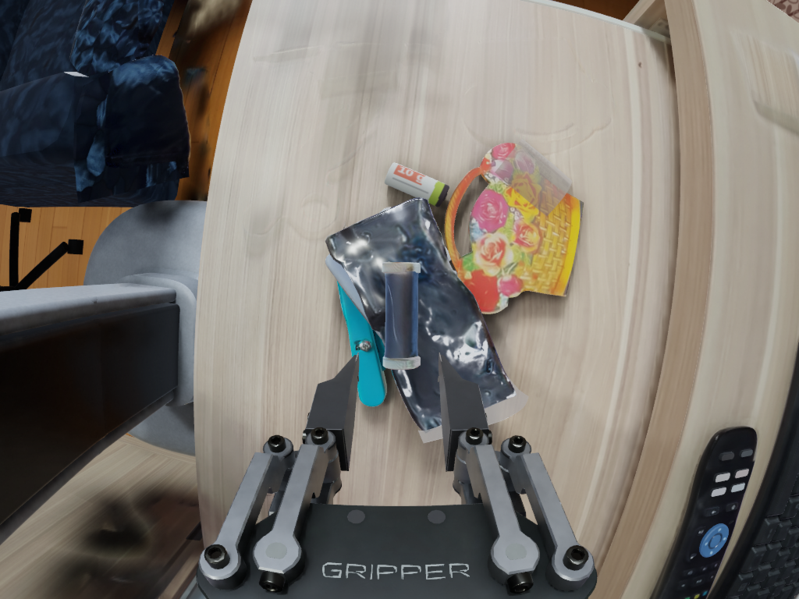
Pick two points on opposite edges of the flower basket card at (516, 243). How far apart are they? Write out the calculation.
Real span ≈ 9.8 cm
Opposite edges: (454, 189), (567, 288)
Span in pixels = √((567 − 454)² + (288 − 189)²) = 150 px
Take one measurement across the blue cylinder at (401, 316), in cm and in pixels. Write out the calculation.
Real span ≈ 5.6 cm
Opposite edges: (401, 262), (401, 369)
Span in pixels = 369 − 262 = 107 px
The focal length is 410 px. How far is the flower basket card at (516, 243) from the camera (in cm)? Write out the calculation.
Distance = focal length × real span ÷ span in pixels = 410 × 9.8 ÷ 150 = 26.8 cm
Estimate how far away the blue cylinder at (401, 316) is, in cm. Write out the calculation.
Distance = focal length × real span ÷ span in pixels = 410 × 5.6 ÷ 107 = 21.5 cm
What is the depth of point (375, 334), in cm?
26.2
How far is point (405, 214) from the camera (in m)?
0.235
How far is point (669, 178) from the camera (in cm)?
26.1
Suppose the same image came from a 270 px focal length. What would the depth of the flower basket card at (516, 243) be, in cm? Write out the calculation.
Distance = focal length × real span ÷ span in pixels = 270 × 9.8 ÷ 150 = 17.6 cm
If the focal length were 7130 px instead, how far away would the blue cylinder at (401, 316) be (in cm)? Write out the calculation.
Distance = focal length × real span ÷ span in pixels = 7130 × 5.6 ÷ 107 = 373.2 cm
